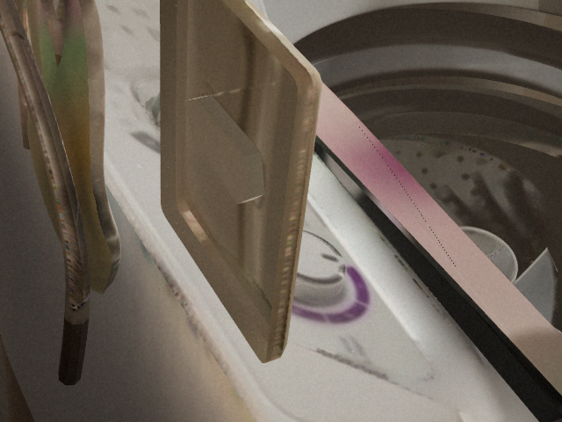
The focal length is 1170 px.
depth at the point at (380, 392) - 585 millimeters
the point at (54, 175) observed depth - 577 millimeters
the point at (425, 316) camera distance - 653 millimeters
Euclidean distance the point at (393, 267) to the point at (425, 316) - 41 millimeters
